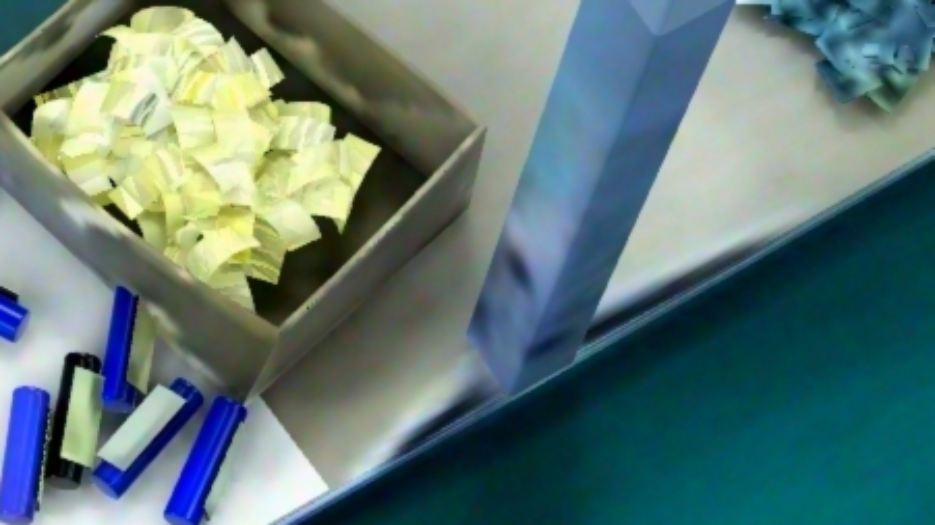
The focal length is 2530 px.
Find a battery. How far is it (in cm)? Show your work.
Location: (79, 418)
Opposite edges: (65, 489), (87, 352)
Size in pixels = √((87 − 65)² + (489 − 352)²) = 139 px
True size ≈ 7.0 cm
Distance = focal length × true size / size in pixels = 2530 × 7.0 / 139 = 127.4 cm
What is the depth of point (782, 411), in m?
1.291
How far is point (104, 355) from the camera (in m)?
1.259
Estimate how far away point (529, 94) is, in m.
1.336
